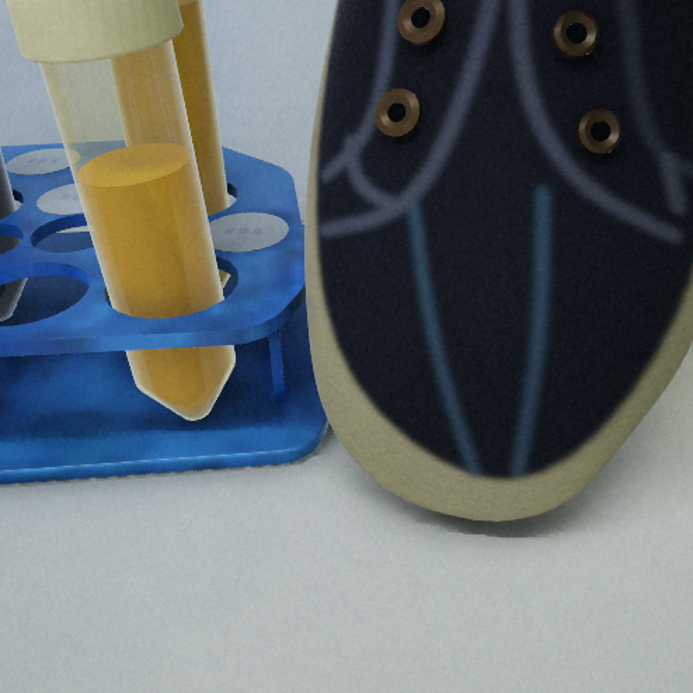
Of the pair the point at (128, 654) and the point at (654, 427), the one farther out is the point at (654, 427).
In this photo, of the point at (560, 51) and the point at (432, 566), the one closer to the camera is the point at (560, 51).
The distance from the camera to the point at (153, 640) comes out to 175 millimetres.
